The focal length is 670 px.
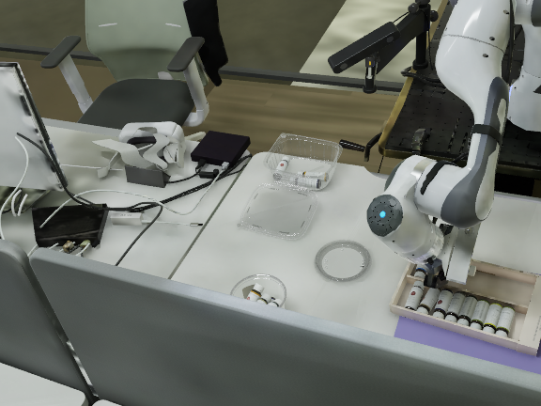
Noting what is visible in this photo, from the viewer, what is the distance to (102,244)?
1664 mm

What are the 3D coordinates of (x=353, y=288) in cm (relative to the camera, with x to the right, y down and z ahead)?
(17.8, 18.5, 146.1)

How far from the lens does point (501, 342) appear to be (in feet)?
4.261

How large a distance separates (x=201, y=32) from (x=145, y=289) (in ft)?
5.814

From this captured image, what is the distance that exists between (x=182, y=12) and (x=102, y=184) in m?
1.008

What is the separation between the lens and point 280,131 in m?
3.180

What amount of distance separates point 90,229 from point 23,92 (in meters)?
0.375

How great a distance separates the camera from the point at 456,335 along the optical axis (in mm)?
1337

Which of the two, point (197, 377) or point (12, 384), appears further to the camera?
point (12, 384)

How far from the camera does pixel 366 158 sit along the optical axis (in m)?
1.810

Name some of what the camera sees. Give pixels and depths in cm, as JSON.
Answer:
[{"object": "flat black box", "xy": [234, 148], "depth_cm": 185.6}, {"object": "headset", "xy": [149, 149], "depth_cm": 180.8}]

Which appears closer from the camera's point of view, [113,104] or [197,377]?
[197,377]

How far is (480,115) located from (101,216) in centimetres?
97.6

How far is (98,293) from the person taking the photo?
3.472 feet

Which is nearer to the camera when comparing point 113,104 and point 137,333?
point 137,333

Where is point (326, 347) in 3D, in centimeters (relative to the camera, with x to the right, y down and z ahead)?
(7.4, 19.2, 90.3)

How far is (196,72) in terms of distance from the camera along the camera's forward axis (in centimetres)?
255.5

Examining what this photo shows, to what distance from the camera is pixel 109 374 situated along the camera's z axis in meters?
1.246
